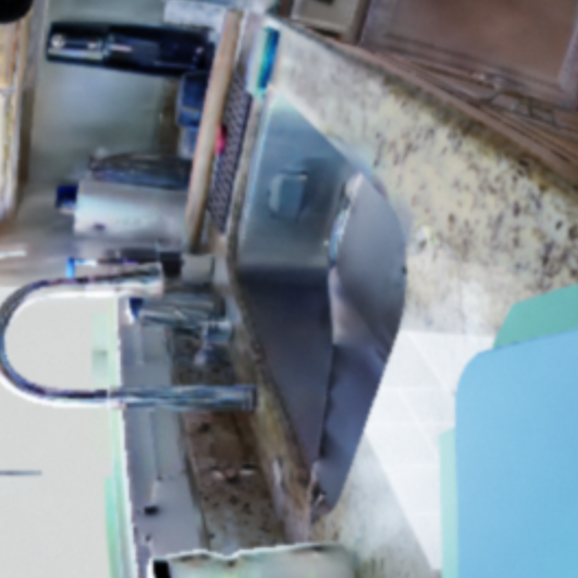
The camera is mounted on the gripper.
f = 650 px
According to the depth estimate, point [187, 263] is 141cm from the camera.
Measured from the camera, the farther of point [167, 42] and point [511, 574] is point [167, 42].
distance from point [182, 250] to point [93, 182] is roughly 28cm
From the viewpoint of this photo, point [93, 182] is 155cm away.
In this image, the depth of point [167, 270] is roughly 141cm.
